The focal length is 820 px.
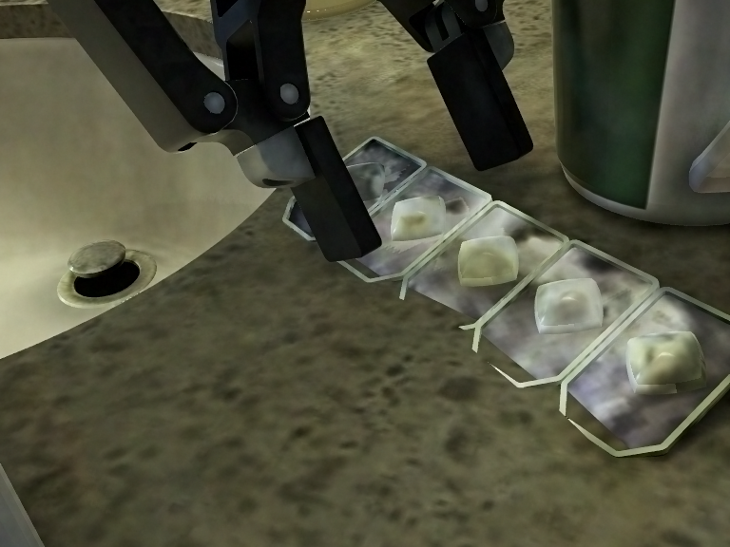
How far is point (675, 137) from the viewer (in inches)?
8.46

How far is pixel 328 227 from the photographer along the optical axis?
0.219 metres

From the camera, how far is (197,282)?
0.237 metres

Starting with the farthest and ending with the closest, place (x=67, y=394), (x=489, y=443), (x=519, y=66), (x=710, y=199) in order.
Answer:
1. (x=519, y=66)
2. (x=710, y=199)
3. (x=67, y=394)
4. (x=489, y=443)

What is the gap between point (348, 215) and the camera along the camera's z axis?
20.9 cm

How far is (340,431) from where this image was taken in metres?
0.184

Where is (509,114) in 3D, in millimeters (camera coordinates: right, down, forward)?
(42, -46, 238)

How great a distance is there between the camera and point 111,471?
181mm

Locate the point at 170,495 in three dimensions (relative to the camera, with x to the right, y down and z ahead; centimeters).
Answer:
(-4.1, 4.7, 17.4)

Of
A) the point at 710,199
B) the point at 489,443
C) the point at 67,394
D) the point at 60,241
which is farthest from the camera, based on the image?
the point at 60,241

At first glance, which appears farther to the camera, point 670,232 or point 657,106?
point 670,232

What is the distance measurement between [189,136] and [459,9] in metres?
0.087

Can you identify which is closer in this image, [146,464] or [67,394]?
[146,464]

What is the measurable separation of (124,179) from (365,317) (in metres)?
0.365

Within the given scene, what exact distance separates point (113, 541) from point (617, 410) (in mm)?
109

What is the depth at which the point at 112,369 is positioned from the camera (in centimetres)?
20.9

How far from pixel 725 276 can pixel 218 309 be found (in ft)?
0.442

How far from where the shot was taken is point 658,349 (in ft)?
0.592

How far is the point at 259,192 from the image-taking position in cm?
44.4

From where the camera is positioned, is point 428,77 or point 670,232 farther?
point 428,77

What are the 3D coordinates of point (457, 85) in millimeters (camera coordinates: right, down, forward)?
(28, -56, 245)

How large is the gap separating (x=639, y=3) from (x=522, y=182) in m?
0.076

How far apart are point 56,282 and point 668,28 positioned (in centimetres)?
43.3
